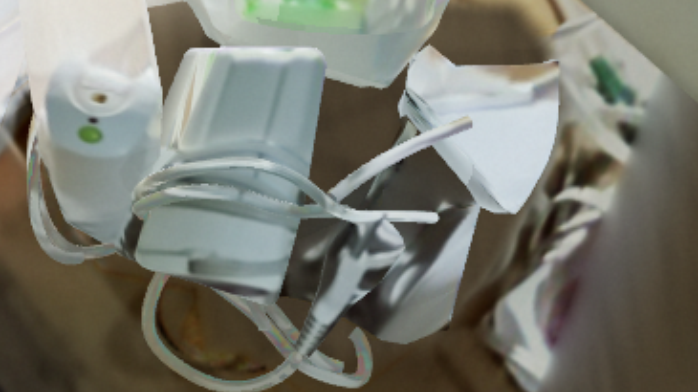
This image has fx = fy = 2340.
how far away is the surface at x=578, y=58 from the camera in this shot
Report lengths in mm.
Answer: roughly 1168mm
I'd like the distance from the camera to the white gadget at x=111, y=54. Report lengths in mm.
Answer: roughly 984mm
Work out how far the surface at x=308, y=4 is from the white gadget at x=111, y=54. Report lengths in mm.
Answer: roughly 99mm
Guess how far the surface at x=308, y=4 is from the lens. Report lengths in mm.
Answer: roughly 1034mm
